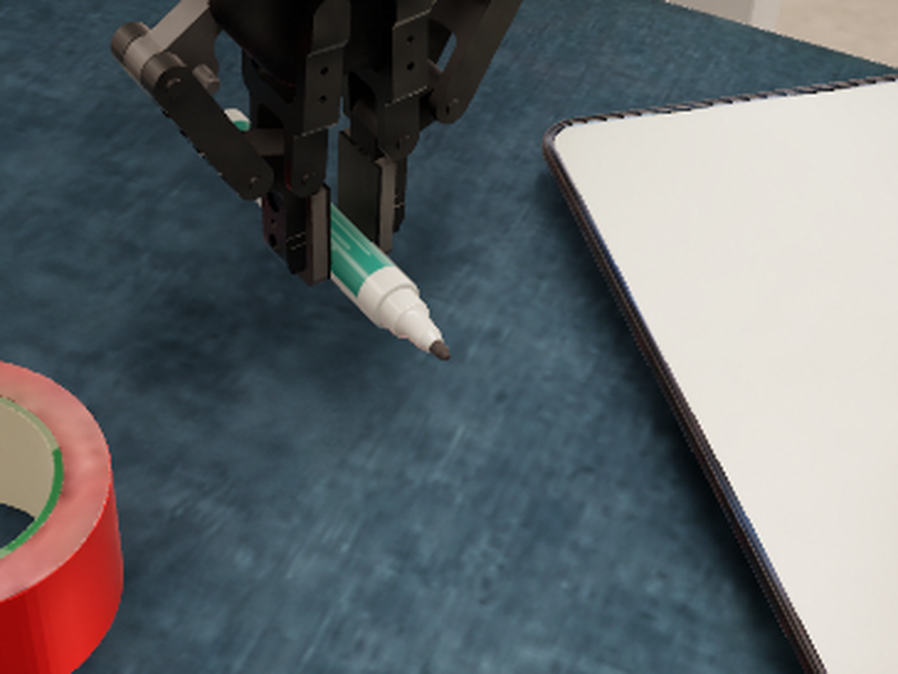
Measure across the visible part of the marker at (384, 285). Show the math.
True size: about 1.7 cm
Endpoints: (360, 310), (399, 271)
Apparent size = sqrt((399 - 360)^2 + (310 - 271)^2) = 55 px
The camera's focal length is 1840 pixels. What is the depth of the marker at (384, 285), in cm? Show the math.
Distance = focal length * true size / apparent size = 1840 * 1.7 / 55 = 56.9 cm
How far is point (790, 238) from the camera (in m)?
0.64
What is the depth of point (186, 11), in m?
0.49
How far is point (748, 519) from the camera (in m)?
0.55
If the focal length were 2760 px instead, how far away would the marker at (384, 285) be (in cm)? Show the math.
Distance = focal length * true size / apparent size = 2760 * 1.7 / 55 = 85.3 cm
